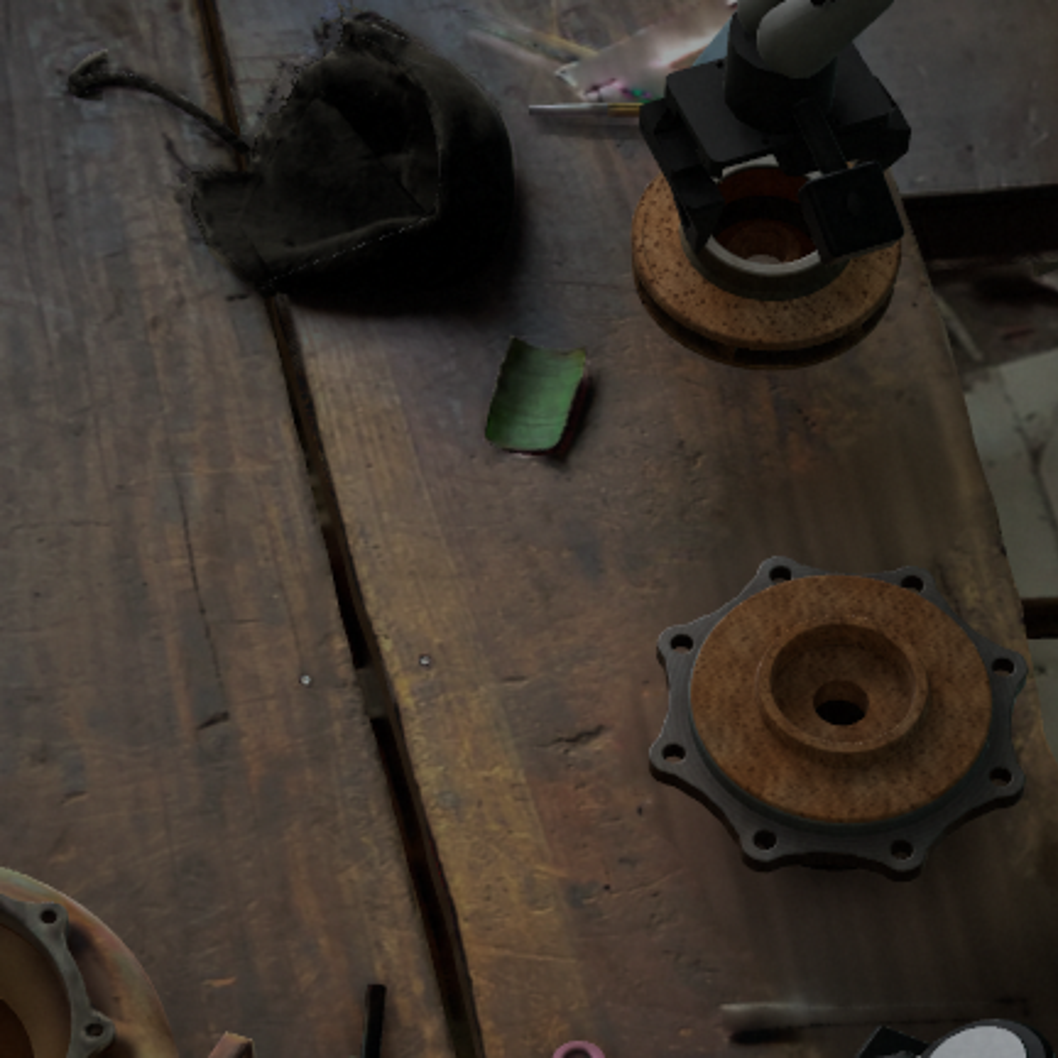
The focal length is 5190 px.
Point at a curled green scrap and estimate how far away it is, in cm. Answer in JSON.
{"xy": [522, 412], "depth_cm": 276.4}
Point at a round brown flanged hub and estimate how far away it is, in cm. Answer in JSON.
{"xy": [826, 748], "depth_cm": 253.9}
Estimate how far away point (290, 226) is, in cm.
279.7
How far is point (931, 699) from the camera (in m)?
2.572
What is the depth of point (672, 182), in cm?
264.8
